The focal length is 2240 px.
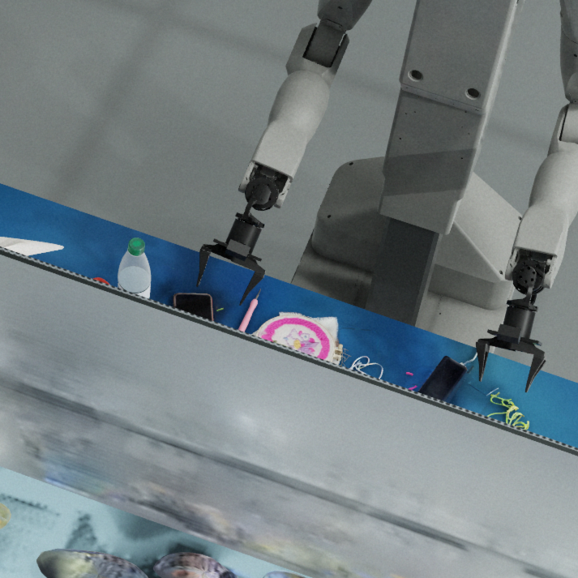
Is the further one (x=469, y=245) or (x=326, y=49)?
(x=469, y=245)

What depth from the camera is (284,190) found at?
4421mm

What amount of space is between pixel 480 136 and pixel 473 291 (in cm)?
68.1

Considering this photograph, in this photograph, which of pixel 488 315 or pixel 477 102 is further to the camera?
pixel 488 315

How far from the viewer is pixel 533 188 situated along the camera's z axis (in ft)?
14.77

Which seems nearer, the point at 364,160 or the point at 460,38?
the point at 460,38

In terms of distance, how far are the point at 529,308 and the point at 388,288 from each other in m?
0.80

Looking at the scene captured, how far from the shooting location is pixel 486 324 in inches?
206.32

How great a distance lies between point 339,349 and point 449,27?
67.9cm

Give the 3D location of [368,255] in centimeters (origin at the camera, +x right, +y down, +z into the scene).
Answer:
(18.7, -7.8, 525.9)

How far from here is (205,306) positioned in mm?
4529

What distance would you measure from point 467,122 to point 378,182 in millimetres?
661

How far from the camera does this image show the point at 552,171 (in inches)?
176.83

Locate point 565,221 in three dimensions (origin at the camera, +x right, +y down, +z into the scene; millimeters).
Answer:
(545, -133, 4403)

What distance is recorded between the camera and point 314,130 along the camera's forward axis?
454.2cm

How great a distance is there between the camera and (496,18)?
14.080ft

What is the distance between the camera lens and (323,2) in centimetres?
458.5
